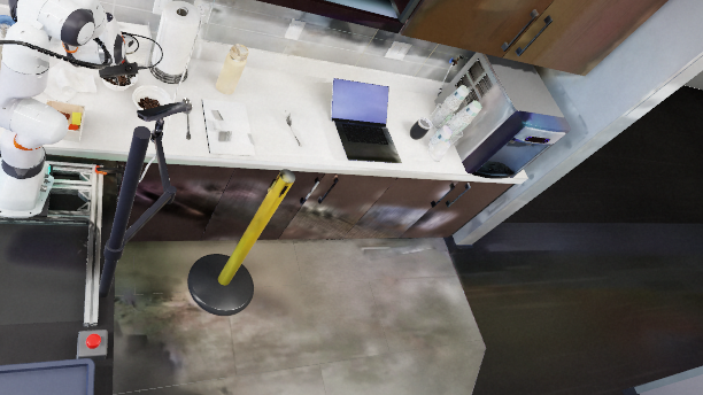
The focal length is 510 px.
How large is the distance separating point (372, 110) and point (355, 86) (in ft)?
0.539

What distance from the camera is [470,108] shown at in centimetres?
267.5

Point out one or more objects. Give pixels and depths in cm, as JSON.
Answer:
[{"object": "wooden box", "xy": [72, 137], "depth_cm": 181.0}, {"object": "cupboard door", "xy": [314, 222], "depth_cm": 285.7}, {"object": "cabinet door", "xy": [562, 25], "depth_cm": 234.3}, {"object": "laptop", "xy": [354, 123], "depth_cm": 259.8}]

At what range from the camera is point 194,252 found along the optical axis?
275.8cm

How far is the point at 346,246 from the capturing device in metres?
3.264

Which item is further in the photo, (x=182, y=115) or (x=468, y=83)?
(x=468, y=83)

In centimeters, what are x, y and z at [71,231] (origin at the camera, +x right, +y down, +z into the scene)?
(-95.4, 11.5, 169.4)

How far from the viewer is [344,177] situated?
99.16 inches

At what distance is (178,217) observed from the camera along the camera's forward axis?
2.439 metres

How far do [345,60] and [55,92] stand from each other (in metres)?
1.378

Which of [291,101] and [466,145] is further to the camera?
[466,145]

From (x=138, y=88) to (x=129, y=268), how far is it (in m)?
0.990

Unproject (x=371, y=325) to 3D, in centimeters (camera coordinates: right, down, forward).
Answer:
(11.7, 75.7, 302.9)

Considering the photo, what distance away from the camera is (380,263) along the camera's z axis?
3.317 metres

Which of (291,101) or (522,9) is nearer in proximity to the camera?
(522,9)

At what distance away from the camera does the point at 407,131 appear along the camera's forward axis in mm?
2780

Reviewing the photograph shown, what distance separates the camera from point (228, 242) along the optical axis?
9.460ft

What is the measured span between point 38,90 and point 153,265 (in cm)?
143.2
